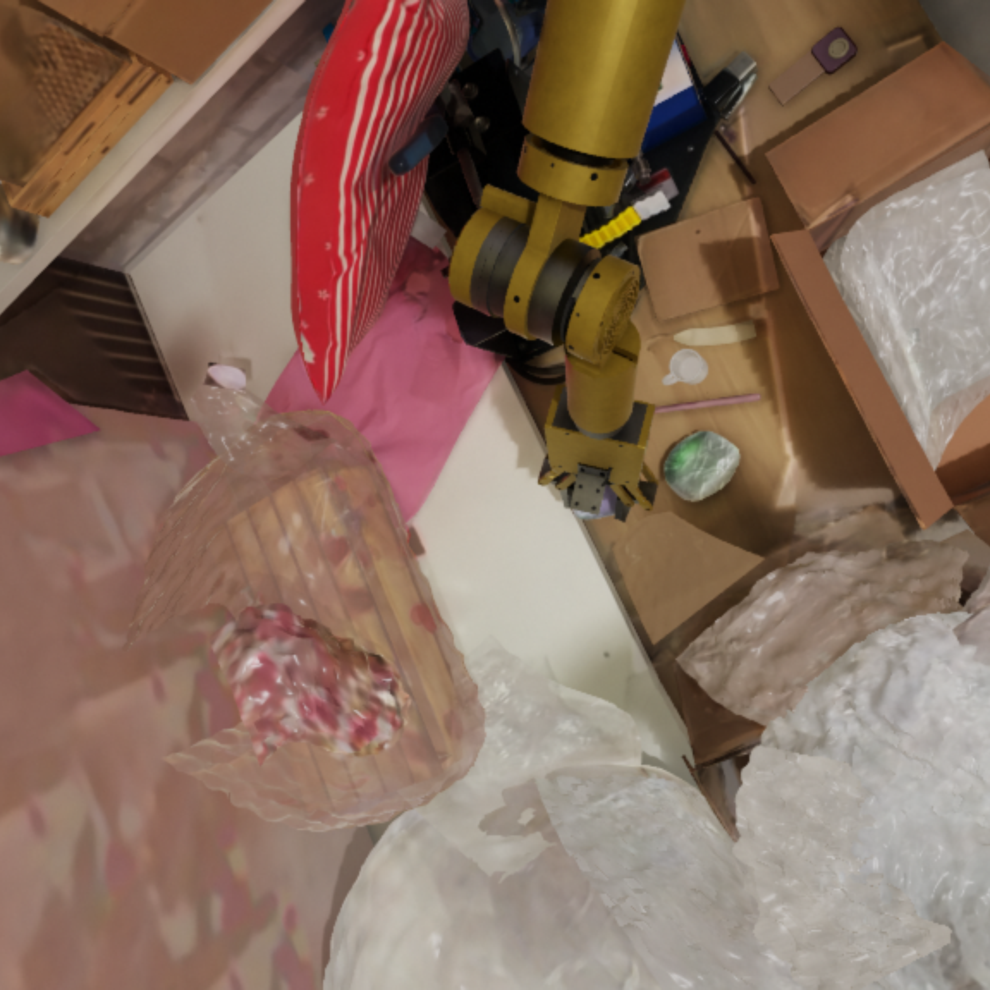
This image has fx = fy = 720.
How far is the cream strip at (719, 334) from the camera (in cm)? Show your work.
True size ≈ 8.4 cm
Edge pixels: (675, 341), (754, 329)
Size in the image = √((754 − 675)² + (341 − 329)²) = 80 px
Distance = focal length × true size ÷ size in the image = 720 × 8.4 ÷ 80 = 75.6 cm
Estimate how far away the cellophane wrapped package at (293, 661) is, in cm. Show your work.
True size ≈ 45.8 cm
Edge pixels: (207, 464), (364, 824)
Size in the image = √((364 − 207)² + (824 − 464)²) = 393 px
Distance = focal length × true size ÷ size in the image = 720 × 45.8 ÷ 393 = 83.9 cm
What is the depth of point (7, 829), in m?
0.64
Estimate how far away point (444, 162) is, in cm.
79.8
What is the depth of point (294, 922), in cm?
82.3
